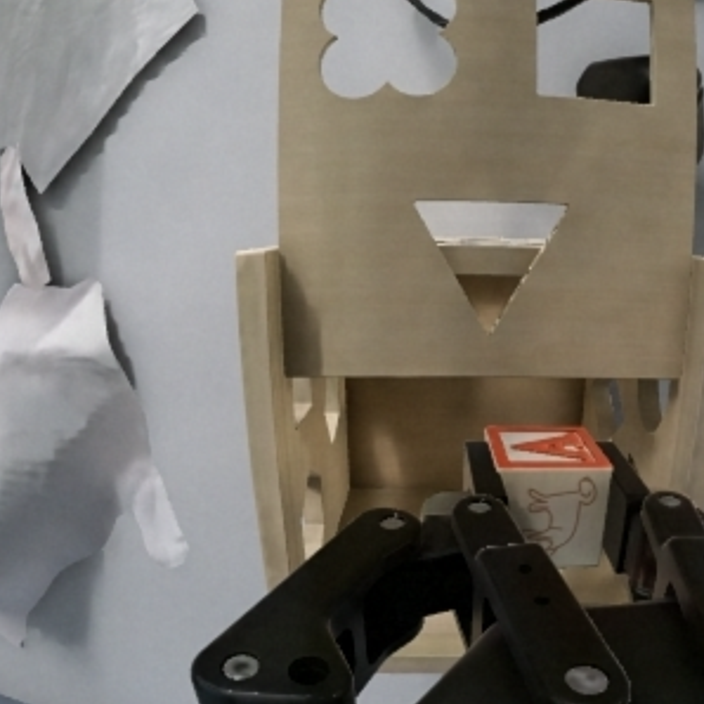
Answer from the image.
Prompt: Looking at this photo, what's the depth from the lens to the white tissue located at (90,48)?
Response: 29.1 cm

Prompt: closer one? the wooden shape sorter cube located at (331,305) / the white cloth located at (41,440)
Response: the wooden shape sorter cube

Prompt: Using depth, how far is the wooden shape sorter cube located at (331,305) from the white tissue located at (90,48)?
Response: 24.0 cm

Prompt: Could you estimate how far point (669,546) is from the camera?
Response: 9.4 cm

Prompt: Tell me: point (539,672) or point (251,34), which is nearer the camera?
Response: point (539,672)

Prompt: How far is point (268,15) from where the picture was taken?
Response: 28.0 cm

